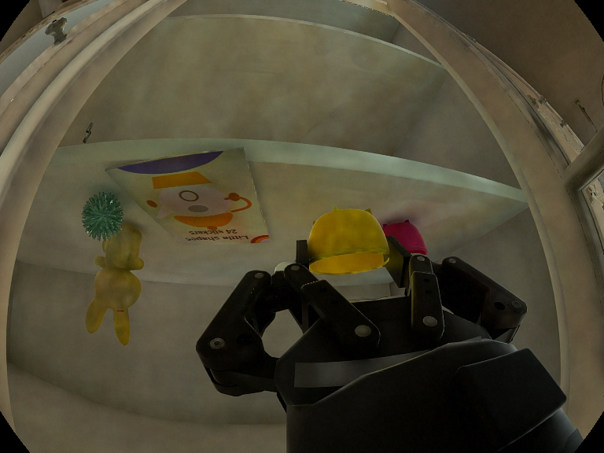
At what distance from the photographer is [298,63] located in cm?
33.8

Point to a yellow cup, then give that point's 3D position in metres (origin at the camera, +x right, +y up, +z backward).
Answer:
[336, 244], at (0.020, -0.010, -0.140)

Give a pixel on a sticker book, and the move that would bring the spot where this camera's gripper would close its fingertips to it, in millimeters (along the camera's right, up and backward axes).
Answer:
[200,189], offset (-103, 42, 11)

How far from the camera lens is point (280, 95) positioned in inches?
15.67

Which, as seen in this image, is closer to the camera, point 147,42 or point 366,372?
point 366,372

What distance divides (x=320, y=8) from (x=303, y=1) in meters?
0.048

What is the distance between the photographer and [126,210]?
0.184m

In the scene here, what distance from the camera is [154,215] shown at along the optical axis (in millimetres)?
191

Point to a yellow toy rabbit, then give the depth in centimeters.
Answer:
(117,285), 17.7 centimeters

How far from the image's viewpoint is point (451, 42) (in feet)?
0.831

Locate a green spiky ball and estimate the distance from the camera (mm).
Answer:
(104,208), 144 mm

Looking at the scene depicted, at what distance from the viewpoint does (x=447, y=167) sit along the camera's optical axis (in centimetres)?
37.7

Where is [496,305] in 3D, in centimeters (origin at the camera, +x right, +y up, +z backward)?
(8.6, -3.5, -7.9)

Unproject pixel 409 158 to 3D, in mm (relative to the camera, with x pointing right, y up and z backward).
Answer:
(240, 152, -496)

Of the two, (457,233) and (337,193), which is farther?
(457,233)

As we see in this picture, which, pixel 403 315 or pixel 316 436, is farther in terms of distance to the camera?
pixel 403 315

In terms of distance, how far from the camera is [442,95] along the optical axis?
0.369 meters

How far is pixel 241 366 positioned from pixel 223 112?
18.04 inches

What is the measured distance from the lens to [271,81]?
1.207 ft

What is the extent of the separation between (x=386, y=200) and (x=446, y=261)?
0.090 meters

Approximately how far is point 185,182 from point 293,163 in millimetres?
75
